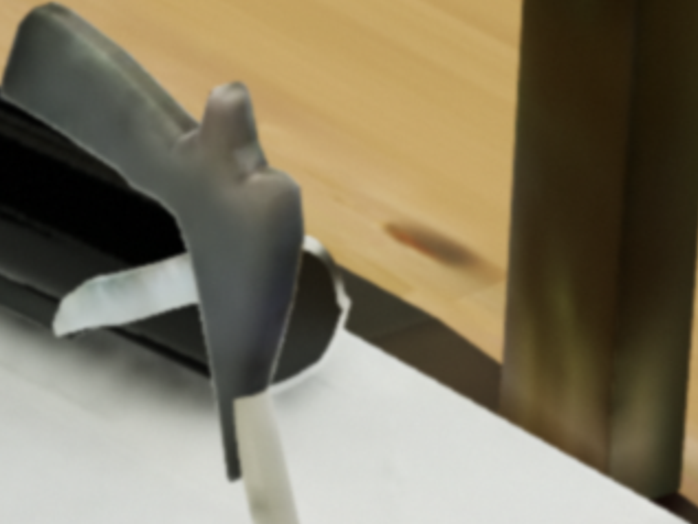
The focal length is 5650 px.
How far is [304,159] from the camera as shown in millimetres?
3802

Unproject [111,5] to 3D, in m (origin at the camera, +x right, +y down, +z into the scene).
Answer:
(-0.168, -0.181, 3.993)

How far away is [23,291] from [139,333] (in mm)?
73

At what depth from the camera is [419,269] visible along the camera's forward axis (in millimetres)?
3675

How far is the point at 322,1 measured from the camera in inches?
158.09

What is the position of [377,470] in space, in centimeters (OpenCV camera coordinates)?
(1.1, 8.2, 223.3)

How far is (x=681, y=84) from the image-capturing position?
302.6 centimetres

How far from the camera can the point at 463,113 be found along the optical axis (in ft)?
12.706

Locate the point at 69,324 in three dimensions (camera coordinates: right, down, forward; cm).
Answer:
(-10.4, 2.3, 210.0)

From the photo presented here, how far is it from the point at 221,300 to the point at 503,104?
187.8cm

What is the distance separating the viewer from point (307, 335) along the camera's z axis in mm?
2266

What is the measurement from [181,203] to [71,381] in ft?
0.901

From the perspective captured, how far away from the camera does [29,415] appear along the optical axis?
2256 millimetres

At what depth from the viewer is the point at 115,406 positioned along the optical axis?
2.266 m

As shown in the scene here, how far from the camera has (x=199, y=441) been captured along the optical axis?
2245 mm
